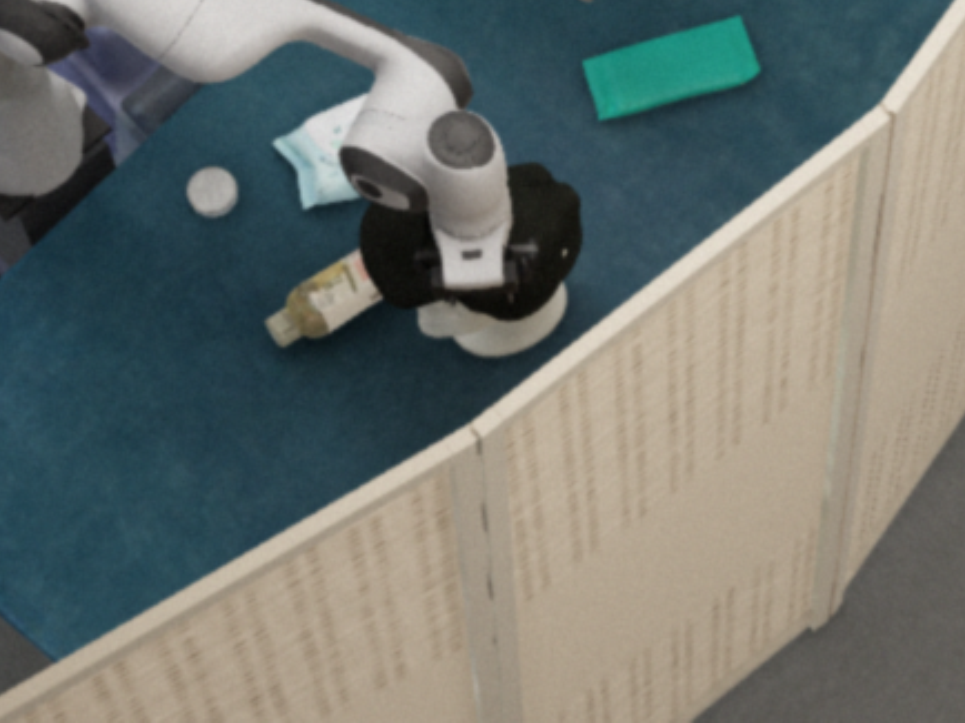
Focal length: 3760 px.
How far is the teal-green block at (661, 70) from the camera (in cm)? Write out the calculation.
Real size ~ 20.5 cm
Edge pixels: (591, 90), (751, 47)
Size in the image = sqrt((751 - 591)**2 + (90 - 47)**2) = 166 px
Distance from the camera = focal length * real size / size in the image = 3760 * 20.5 / 166 = 464.3 cm
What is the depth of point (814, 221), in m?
3.674
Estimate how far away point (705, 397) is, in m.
3.879
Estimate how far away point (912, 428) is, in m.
4.905
